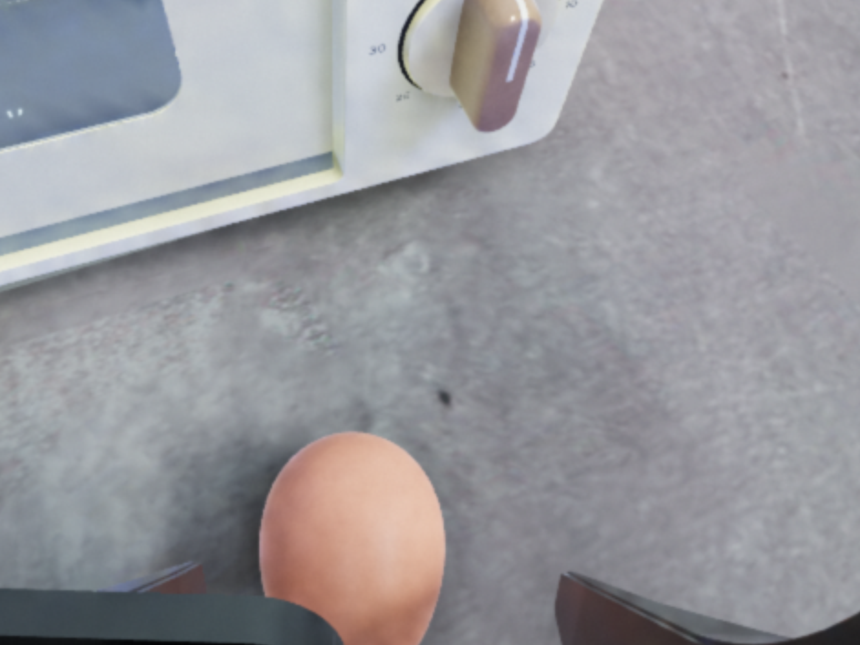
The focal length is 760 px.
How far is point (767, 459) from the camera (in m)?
0.207
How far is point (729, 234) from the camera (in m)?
0.237
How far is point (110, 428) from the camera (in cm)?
21.0
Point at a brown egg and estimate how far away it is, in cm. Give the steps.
Pixel: (320, 508)
Opposite edges: (285, 464), (426, 630)
Apparent size = √((426 − 285)² + (630 − 464)²) = 218 px
Physical size ≈ 4.7 cm
Distance = focal length × physical size ÷ apparent size = 760 × 4.7 ÷ 218 = 16.4 cm
